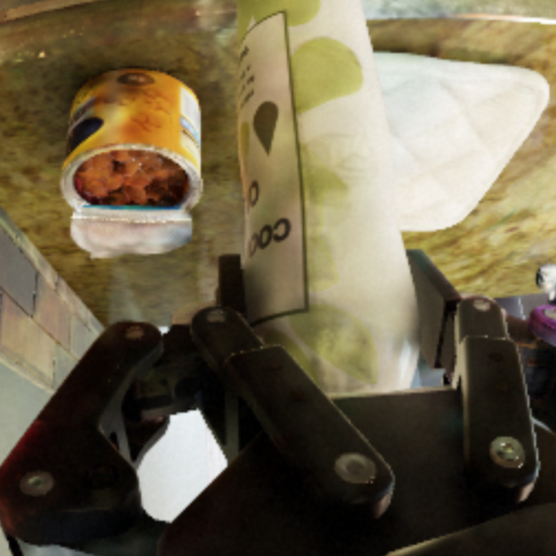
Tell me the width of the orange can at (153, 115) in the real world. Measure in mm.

I'd say 77 millimetres.

